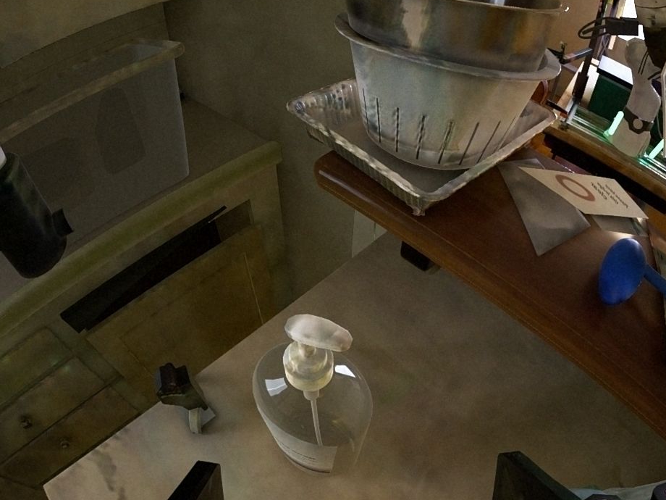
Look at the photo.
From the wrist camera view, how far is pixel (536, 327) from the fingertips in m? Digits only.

0.273

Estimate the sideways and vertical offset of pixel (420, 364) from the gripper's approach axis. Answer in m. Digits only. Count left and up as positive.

[-0.107, -0.025]

